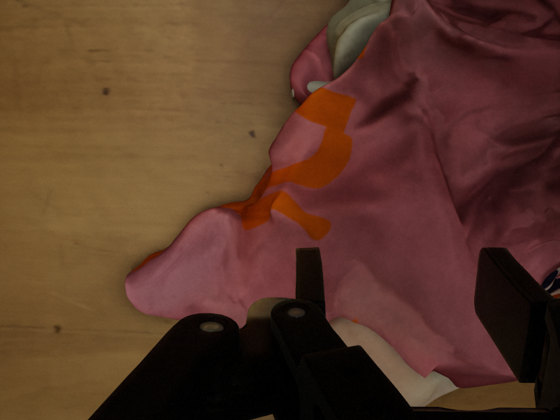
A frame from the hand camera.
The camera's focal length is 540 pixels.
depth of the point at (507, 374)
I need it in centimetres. 29.2 centimetres
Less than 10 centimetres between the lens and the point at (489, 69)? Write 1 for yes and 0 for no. 0
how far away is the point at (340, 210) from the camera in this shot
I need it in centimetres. 26.6 centimetres
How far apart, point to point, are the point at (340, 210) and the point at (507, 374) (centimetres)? 13.1 centimetres
